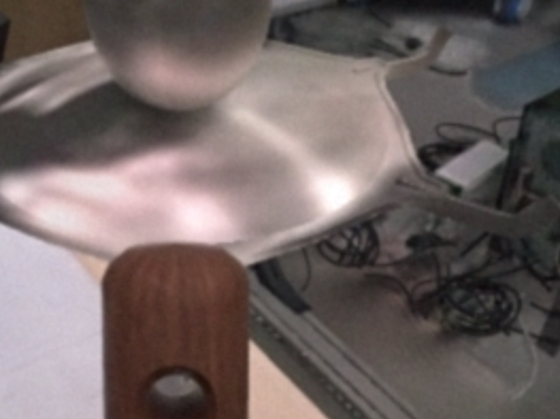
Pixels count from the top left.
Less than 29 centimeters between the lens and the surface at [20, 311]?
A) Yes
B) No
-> B
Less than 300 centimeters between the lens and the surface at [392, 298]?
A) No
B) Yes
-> B
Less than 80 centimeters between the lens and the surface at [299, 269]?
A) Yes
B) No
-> B
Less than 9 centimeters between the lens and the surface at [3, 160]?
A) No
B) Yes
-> A
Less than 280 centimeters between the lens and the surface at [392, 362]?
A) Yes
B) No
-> A
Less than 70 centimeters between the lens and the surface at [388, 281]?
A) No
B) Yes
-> A
